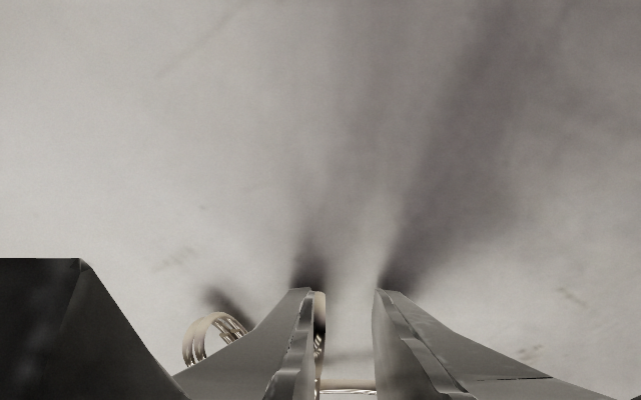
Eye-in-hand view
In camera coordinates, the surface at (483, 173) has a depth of 11 centimetres.
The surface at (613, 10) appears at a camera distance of 9 centimetres.
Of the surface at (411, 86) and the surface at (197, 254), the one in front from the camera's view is the surface at (411, 86).
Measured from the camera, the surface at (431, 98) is 10 centimetres away.
